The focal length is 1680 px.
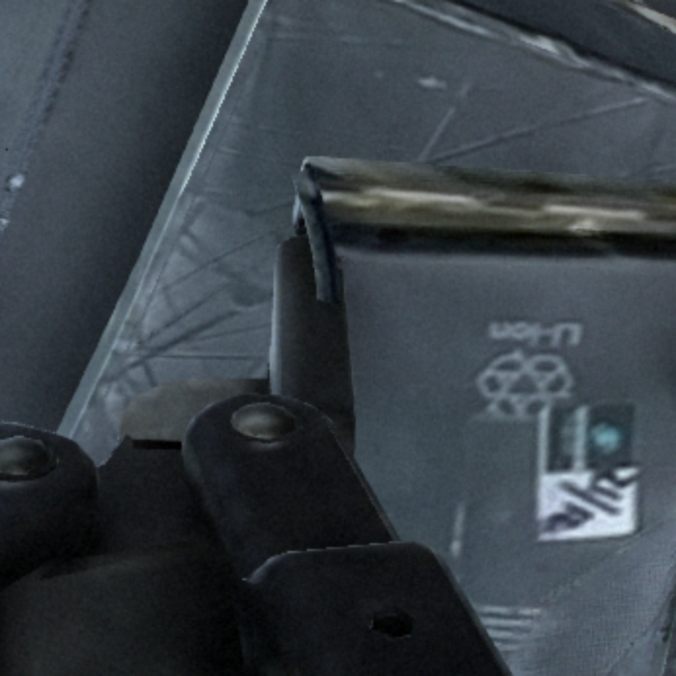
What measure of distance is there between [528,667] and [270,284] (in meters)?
0.084

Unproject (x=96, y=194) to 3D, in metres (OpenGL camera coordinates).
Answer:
(-0.041, 0.024, -0.281)

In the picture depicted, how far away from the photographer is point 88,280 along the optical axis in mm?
293

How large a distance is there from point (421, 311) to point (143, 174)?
0.126m

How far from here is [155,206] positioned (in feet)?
0.927

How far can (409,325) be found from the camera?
16.3 centimetres

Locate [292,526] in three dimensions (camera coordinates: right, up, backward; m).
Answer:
(-0.003, -0.012, -0.113)

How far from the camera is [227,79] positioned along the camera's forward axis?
242mm

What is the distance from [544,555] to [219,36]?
4.41 inches

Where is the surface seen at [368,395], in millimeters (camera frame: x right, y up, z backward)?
(3, -6, -169)

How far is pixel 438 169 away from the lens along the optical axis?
0.517ft

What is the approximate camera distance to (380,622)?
9.8cm

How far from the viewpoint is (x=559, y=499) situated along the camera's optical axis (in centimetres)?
17.9

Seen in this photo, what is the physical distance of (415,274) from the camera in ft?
0.520

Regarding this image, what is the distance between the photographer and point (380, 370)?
0.166m

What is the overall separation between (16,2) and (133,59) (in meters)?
0.020
